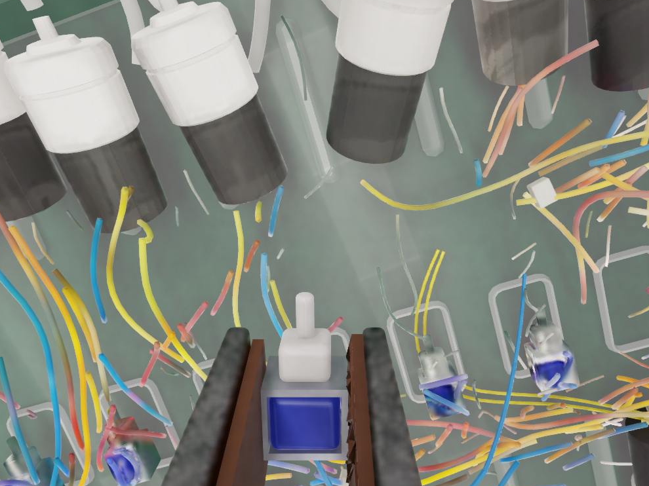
how much behind the surface at [551, 16] is the surface at [442, 422]
A. 3 cm
B. 2 cm

A. 3 cm

how much behind the surface at [163, 26] is the surface at [275, 145]
Roughly is fine.

3 cm

how much behind the surface at [363, 371] is the surface at [52, 137]
A. 3 cm
B. 1 cm
C. 2 cm
D. 5 cm

D. 5 cm

What depth does the camera see the surface at [40, 291] at?
A. 14 cm
B. 8 cm

A. 14 cm

